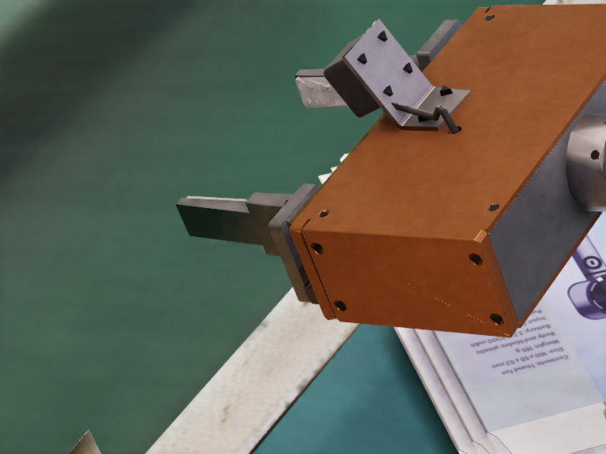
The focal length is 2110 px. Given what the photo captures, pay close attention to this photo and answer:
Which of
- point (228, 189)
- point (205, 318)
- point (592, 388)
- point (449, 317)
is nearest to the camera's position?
point (449, 317)

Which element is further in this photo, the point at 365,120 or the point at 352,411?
the point at 365,120

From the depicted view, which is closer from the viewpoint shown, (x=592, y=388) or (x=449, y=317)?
(x=449, y=317)

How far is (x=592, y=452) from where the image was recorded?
0.914 m

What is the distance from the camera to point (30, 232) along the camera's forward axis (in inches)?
41.09

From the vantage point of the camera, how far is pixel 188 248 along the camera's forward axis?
103.8 cm

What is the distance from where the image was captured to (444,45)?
866mm

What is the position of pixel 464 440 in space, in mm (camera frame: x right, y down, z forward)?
(71, 94, 926)

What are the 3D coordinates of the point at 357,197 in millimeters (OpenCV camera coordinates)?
(20, -11, 775)

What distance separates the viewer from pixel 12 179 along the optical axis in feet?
3.515

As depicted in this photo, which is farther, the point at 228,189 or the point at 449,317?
the point at 228,189

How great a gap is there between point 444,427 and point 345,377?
53mm

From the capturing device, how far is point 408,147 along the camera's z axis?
793 millimetres

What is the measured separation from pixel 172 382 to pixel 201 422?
3.9 centimetres

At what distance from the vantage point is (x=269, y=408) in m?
0.948

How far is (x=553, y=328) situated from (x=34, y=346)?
242 mm

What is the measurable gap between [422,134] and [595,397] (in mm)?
196

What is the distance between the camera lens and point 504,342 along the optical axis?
0.959m

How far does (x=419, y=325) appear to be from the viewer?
2.520ft

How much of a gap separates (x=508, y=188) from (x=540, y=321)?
233mm

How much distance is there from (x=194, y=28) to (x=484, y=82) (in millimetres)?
374

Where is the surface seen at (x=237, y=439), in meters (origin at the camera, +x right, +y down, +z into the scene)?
(-0.029, 0.094, 0.935)

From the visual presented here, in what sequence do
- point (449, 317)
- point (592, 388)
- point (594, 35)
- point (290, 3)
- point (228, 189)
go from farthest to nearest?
1. point (290, 3)
2. point (228, 189)
3. point (592, 388)
4. point (594, 35)
5. point (449, 317)
